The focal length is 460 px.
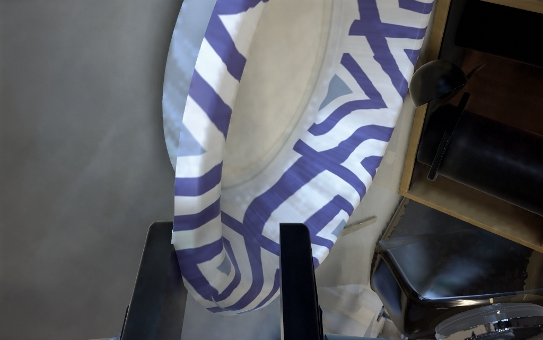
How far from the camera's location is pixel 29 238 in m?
0.104

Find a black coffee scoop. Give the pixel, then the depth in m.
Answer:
[440,74], 0.332 m

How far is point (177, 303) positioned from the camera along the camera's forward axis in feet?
0.330

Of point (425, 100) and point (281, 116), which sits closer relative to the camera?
point (281, 116)

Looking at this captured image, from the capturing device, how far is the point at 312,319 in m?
0.084

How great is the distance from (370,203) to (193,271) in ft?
1.071

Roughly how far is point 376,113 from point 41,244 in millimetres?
145

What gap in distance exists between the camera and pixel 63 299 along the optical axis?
121mm

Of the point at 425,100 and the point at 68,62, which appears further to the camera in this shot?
the point at 425,100

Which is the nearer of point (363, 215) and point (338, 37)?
point (338, 37)

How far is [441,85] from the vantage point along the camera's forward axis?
33.1 centimetres

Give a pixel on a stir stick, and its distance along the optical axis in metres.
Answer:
(353, 228), 0.379 metres

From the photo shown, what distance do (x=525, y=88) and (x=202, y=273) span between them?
0.465 m

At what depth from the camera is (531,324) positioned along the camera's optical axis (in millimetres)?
445

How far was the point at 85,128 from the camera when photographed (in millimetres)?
105

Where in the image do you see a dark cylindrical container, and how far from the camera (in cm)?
(518, 151), 40.2 cm

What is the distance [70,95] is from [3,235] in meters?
0.033

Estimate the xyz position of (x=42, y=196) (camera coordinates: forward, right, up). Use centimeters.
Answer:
(10.3, -5.1, -0.6)

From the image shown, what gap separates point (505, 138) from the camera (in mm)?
410

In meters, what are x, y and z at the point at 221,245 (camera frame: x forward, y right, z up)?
(0.104, -0.011, -0.017)
